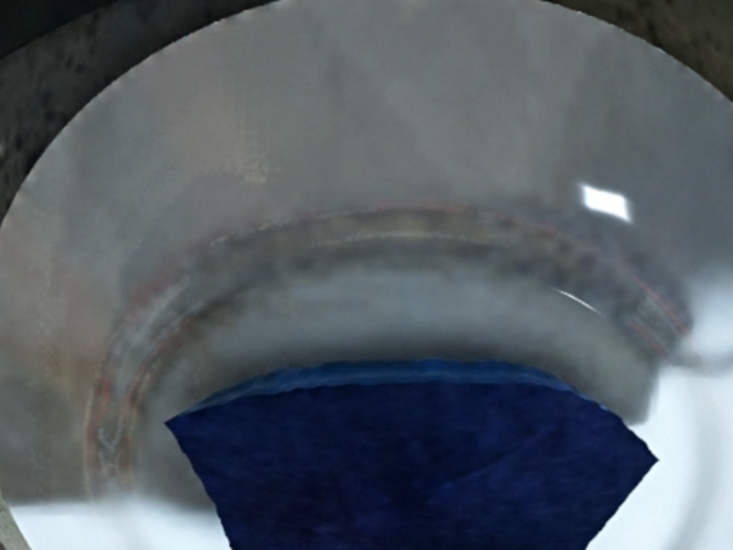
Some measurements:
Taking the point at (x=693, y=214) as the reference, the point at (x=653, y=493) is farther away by 2.4 centimetres.
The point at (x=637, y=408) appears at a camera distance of 7.7 centimetres.
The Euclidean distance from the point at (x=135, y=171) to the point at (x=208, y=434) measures 4.3 centimetres.
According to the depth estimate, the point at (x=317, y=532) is 6.7 centimetres from the camera.
